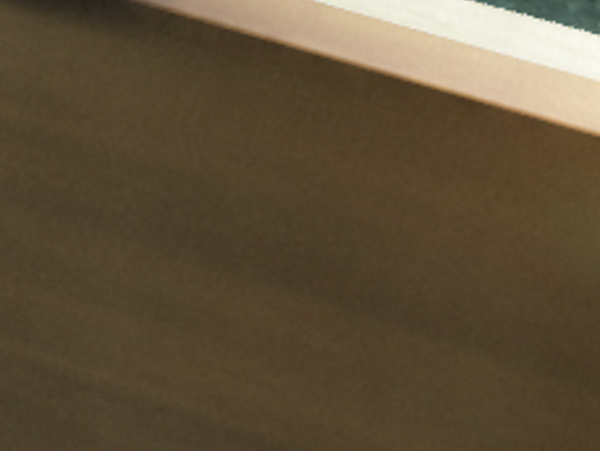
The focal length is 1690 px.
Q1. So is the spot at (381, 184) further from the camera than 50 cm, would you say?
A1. No

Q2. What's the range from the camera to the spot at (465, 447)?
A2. 37.5 cm

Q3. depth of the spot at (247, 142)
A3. 34.2 cm

